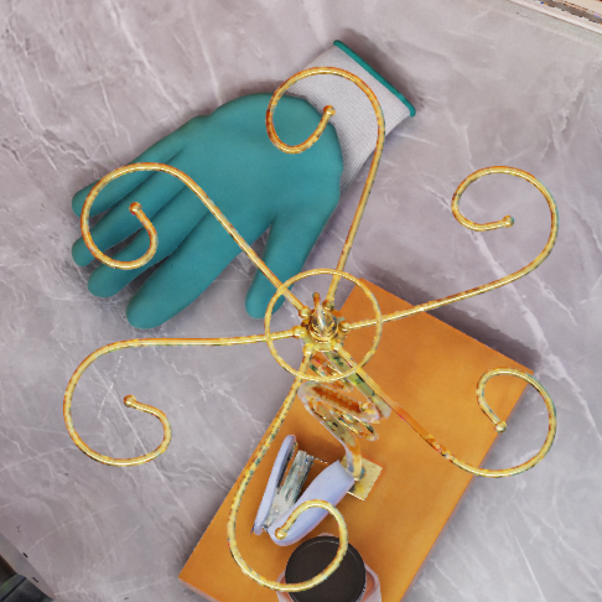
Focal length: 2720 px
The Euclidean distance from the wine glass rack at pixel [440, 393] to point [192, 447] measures 0.15 m.
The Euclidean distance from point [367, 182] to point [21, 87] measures 0.44 m.
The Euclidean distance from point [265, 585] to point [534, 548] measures 0.36 m.
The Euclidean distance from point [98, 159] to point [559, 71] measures 0.29 m.
